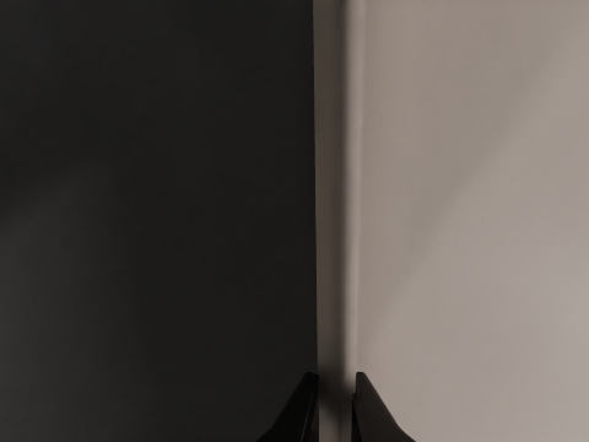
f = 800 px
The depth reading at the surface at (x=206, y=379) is 0.270 m.
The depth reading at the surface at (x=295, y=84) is 0.223 m.
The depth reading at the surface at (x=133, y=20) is 0.198 m.
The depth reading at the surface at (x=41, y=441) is 0.258 m.
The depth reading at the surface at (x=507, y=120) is 0.163 m.
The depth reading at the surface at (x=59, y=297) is 0.232 m.
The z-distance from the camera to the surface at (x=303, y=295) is 0.266 m.
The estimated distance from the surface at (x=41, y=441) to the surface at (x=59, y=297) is 0.056 m.
